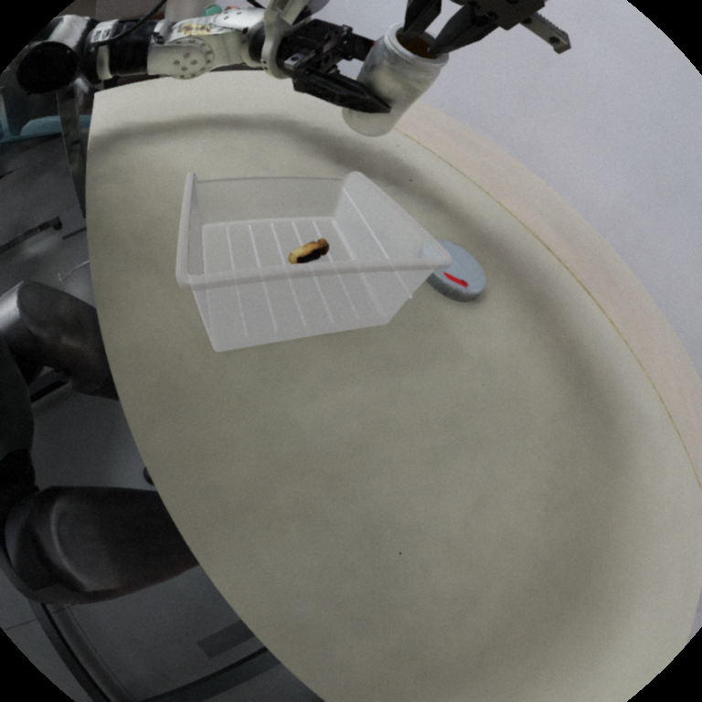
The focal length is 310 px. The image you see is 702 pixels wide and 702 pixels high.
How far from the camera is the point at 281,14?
12.0cm

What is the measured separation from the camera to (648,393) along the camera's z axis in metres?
0.219

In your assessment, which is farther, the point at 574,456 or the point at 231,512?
the point at 574,456

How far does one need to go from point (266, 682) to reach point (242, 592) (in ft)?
3.004

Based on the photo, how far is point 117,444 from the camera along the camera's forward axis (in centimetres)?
69.1

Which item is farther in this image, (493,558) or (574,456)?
(574,456)

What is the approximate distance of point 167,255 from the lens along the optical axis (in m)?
0.139

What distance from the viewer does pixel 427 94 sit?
642 mm

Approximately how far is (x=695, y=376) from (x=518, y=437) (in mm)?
663

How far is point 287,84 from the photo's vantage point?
0.414m

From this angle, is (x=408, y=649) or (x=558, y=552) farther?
(x=558, y=552)

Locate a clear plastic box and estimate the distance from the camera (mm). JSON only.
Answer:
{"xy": [261, 213], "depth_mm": 167}

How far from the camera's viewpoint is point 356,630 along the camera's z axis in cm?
7.8

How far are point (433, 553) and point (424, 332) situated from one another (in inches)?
4.24

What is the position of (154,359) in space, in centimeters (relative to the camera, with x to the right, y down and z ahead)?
(-8.2, 0.4, 11.0)

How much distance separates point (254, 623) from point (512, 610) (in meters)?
0.111

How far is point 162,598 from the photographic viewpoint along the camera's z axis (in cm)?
51.5

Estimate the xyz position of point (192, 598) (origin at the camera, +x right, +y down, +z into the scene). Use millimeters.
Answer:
(-416, 649, 546)
